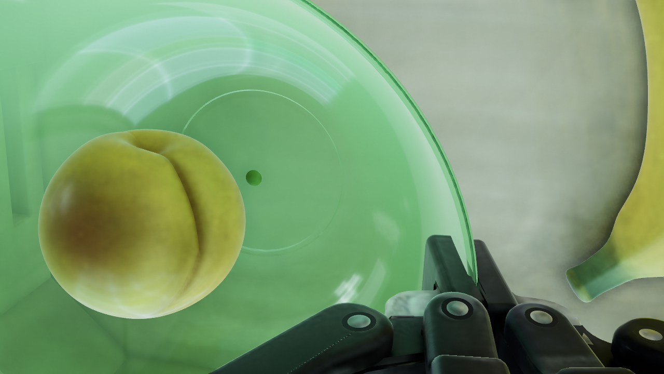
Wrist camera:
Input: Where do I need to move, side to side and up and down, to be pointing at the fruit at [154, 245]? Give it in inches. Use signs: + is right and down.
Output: [-3.1, 0.0]
